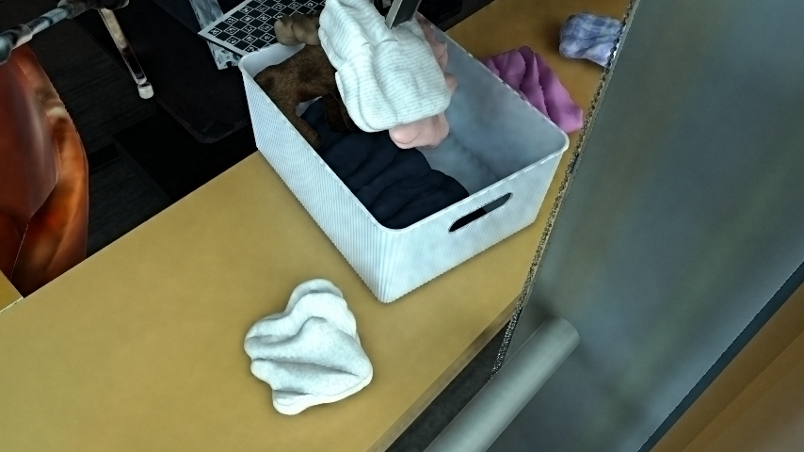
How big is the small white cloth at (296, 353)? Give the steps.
True size ≈ 13.0 cm
Opposite edges: (254, 374), (355, 324)
Apparent size = √((355 − 254)² + (374 − 324)²) = 113 px
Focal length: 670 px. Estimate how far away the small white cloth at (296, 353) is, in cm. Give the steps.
Depth = focal length × true size / apparent size = 670 × 13.0 / 113 = 77.1 cm
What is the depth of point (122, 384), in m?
0.775
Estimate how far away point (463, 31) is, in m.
1.260
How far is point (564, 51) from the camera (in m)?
1.199
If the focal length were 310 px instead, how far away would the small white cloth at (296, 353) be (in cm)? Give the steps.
Depth = focal length × true size / apparent size = 310 × 13.0 / 113 = 35.7 cm
